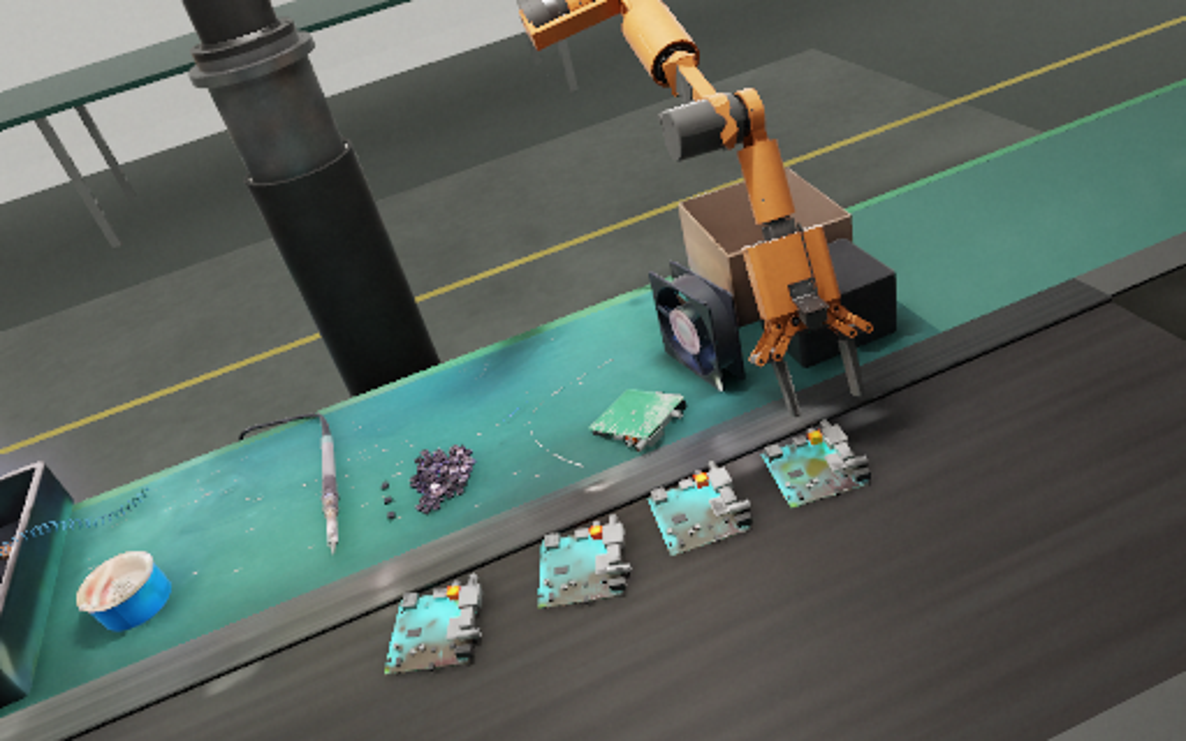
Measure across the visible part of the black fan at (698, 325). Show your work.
Real size ~ 15.1 cm
Endpoints: (687, 268), (710, 384)
Apparent size = sqrt((710 - 687)**2 + (384 - 268)**2) = 118 px
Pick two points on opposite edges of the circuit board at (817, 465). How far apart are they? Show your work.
Real size ~ 8.8 cm
Endpoints: (778, 484), (849, 450)
Apparent size = sqrt((849 - 778)**2 + (484 - 450)**2) = 79 px
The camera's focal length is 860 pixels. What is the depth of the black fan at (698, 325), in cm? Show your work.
Distance from the camera = focal length * real size / apparent size = 860 * 15.1 / 118 = 110.1 cm
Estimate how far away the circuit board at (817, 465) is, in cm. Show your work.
Distance from the camera = focal length * real size / apparent size = 860 * 8.8 / 79 = 95.8 cm
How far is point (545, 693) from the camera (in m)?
0.814
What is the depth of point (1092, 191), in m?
1.289
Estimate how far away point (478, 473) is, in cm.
108.4
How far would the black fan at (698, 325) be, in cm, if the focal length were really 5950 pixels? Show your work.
Distance from the camera = focal length * real size / apparent size = 5950 * 15.1 / 118 = 761.4 cm
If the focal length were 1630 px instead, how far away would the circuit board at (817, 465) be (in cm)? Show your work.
Distance from the camera = focal length * real size / apparent size = 1630 * 8.8 / 79 = 181.6 cm
